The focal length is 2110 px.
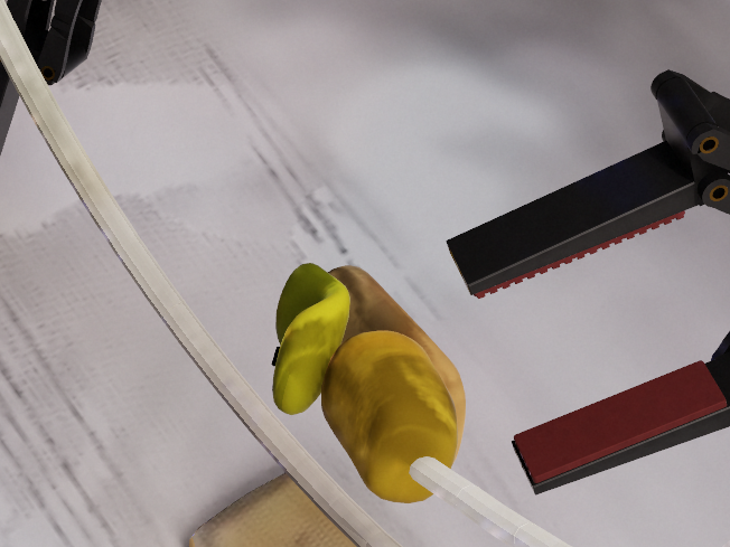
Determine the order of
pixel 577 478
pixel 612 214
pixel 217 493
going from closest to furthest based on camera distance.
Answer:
pixel 612 214 → pixel 577 478 → pixel 217 493

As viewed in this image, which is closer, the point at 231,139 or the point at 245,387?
the point at 245,387

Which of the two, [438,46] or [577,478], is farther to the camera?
[438,46]

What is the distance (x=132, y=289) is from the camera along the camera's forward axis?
1.09 m

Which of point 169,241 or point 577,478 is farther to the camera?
point 169,241

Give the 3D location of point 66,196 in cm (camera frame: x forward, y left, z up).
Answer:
(110.8, 15.7, 4.1)

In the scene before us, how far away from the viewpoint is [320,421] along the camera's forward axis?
106.4 centimetres

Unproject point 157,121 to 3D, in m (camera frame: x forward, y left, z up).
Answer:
(1.137, 0.112, 0.082)

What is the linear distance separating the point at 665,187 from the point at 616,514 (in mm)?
451

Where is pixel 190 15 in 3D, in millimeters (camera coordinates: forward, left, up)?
(1172, 97, 144)

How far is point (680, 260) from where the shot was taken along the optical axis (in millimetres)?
1134

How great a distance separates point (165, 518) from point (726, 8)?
45.3 centimetres

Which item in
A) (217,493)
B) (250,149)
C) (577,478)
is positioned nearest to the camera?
(577,478)

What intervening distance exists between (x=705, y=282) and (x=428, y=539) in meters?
0.22

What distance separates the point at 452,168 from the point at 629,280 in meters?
0.11

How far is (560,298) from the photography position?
1.11 m

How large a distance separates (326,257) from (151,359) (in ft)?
0.36

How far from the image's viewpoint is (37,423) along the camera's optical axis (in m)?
1.04

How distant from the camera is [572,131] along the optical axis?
1.17 metres

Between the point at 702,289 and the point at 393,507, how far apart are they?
214 millimetres

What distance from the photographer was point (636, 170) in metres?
0.64

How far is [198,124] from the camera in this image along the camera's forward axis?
1.14m

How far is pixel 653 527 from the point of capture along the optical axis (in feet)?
3.47
